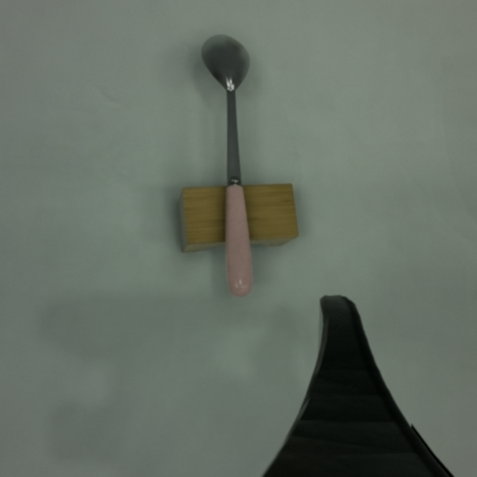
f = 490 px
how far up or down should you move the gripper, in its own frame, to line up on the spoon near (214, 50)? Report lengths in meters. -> Shift 0.048 m up.
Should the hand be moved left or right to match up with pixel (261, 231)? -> Left, I think.
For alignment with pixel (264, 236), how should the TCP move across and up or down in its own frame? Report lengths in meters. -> The gripper should go 0.033 m left and 0.037 m down.
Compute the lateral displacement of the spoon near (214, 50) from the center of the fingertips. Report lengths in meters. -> Estimate: 0.060 m left.
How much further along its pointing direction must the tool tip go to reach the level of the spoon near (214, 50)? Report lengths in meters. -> 0.179 m more.
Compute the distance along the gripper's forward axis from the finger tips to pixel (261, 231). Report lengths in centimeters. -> 13.2 cm forward.
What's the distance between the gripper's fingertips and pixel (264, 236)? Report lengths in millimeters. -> I estimate 140 mm.
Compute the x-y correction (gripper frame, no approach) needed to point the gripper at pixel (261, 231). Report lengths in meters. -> The sideways and vertical offset from the gripper's axis to pixel (261, 231) is 0.035 m left and 0.035 m down.
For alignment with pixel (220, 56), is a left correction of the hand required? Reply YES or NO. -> YES.
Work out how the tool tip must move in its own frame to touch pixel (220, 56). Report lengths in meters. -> The fingertips will meet pixel (220, 56) after a gripper-frame move of 0.056 m left, 0.046 m up and 0.175 m forward.
